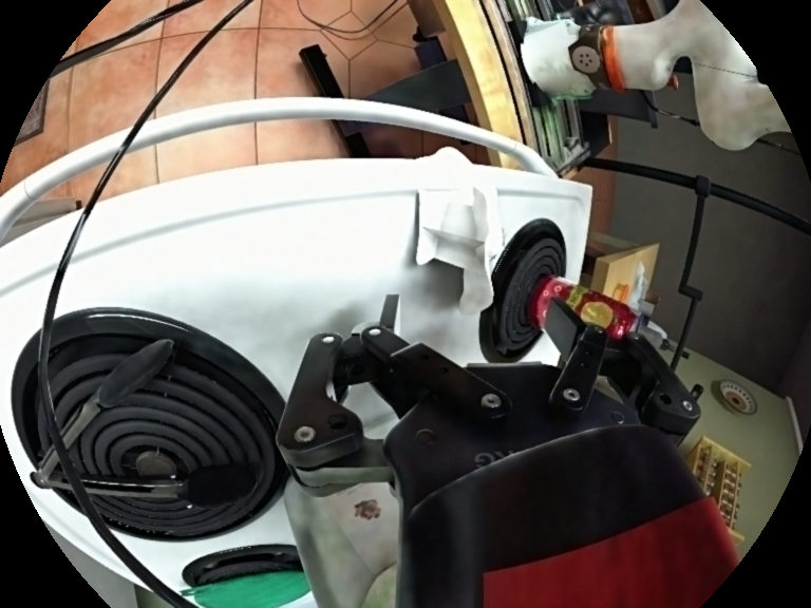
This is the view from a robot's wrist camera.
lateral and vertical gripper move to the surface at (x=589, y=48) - Right: 22.2 cm, up: 30.3 cm
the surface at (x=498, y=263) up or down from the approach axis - Down
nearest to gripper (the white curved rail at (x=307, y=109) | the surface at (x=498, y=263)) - The surface at (x=498, y=263)
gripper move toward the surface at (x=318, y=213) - Left: 9.0 cm, up: 5.0 cm, forward: 0.6 cm
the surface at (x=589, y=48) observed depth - 24.8 cm
